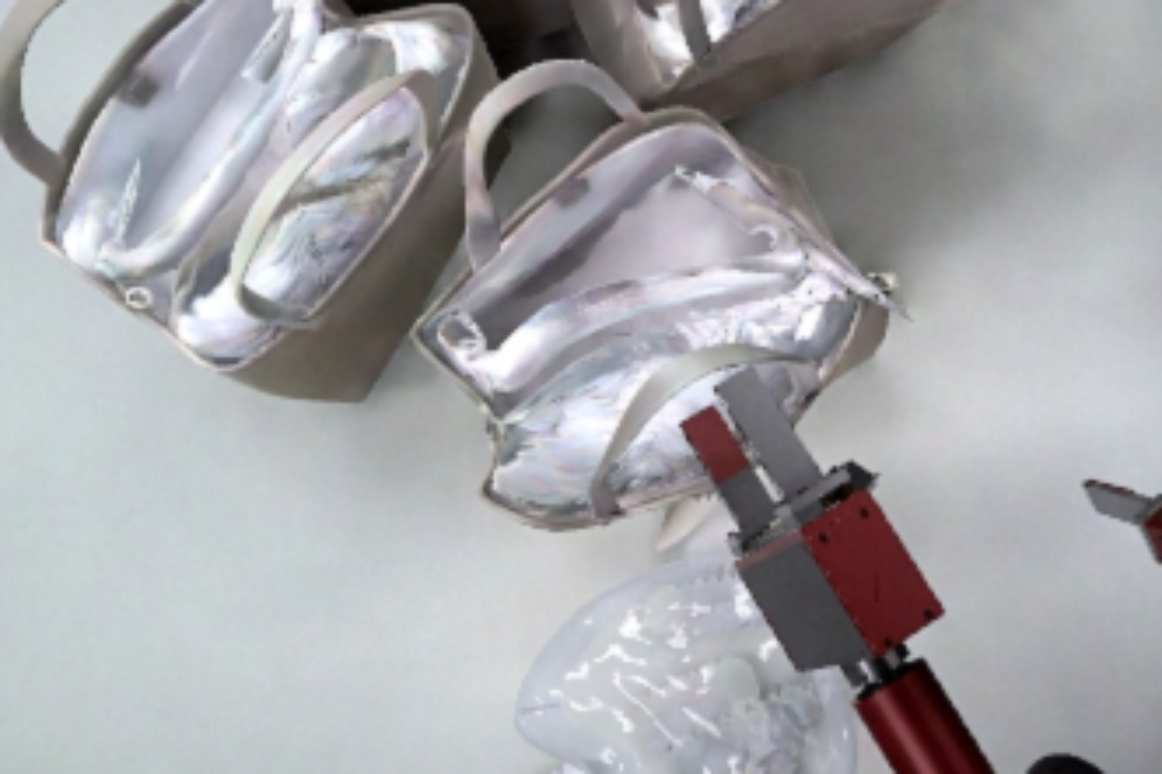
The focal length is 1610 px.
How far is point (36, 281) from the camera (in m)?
1.41
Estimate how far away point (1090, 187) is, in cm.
132.1
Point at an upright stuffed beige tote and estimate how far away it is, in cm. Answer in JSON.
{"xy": [659, 208], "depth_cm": 115.1}
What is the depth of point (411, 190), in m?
1.07
